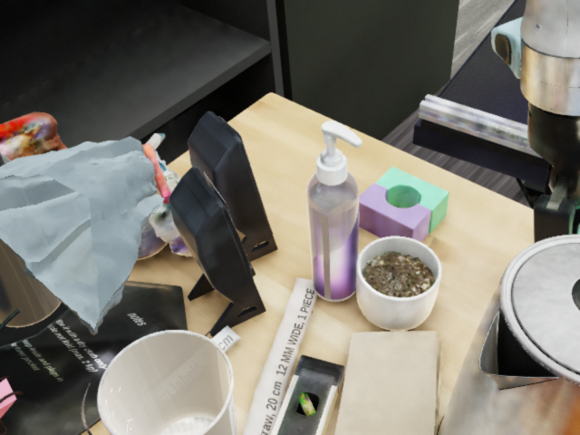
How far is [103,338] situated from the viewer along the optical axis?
62.3 centimetres

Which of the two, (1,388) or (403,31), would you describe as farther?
(403,31)

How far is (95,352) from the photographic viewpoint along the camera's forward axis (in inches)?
24.08

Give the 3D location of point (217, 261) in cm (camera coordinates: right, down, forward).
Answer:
(-6.5, 3.9, 58.2)

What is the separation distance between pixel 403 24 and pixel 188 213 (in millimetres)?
1753

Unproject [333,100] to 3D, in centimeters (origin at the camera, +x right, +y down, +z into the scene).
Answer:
(13.5, -36.0, 201.7)

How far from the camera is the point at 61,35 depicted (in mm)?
1599

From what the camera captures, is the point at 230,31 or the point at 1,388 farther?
the point at 230,31

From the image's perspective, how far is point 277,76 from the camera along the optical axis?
175.6cm

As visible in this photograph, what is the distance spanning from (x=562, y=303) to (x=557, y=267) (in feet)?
0.094

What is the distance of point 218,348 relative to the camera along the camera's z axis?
0.502m

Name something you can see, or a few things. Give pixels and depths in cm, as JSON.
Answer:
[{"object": "long white strip", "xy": [278, 378], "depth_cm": 60.4}, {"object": "purple pump bottle", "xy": [336, 262], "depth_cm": 62.5}, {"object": "small spirit level", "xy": [310, 375], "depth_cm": 59.8}, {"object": "black speaker", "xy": [193, 209], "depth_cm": 55.9}]

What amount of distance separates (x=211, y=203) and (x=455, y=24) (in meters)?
2.114

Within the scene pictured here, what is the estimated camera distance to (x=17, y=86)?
1568 mm

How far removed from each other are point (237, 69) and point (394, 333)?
3.706ft

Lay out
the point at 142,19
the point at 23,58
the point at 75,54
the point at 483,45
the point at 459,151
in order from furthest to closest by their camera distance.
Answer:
1. the point at 142,19
2. the point at 75,54
3. the point at 23,58
4. the point at 483,45
5. the point at 459,151

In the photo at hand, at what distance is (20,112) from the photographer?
1.531 metres

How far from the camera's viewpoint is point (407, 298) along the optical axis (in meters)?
0.604
